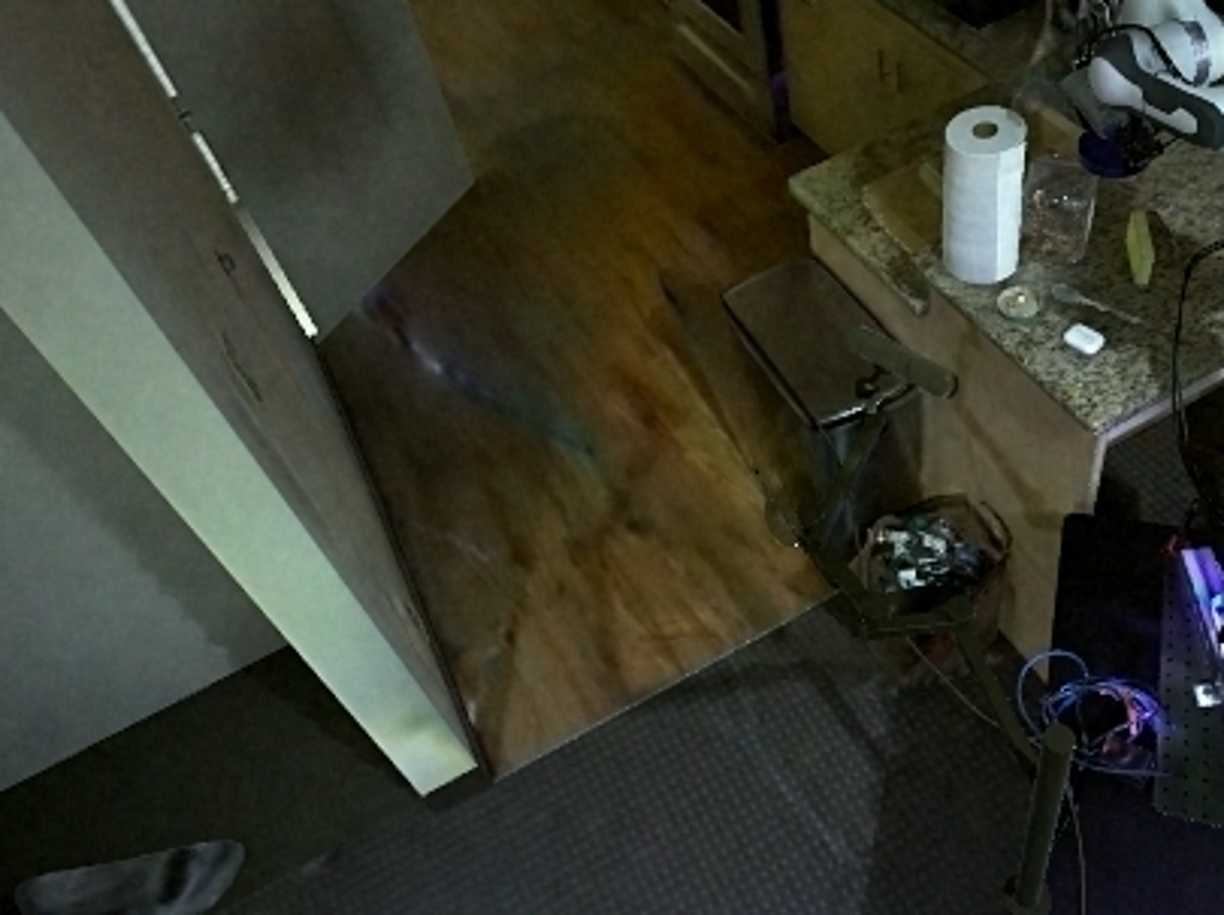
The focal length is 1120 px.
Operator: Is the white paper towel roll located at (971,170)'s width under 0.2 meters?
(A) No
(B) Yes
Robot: (B) Yes
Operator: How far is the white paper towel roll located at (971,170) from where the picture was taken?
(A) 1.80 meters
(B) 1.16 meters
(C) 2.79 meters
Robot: (A) 1.80 meters
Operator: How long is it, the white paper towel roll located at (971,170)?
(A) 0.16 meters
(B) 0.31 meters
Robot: (B) 0.31 meters
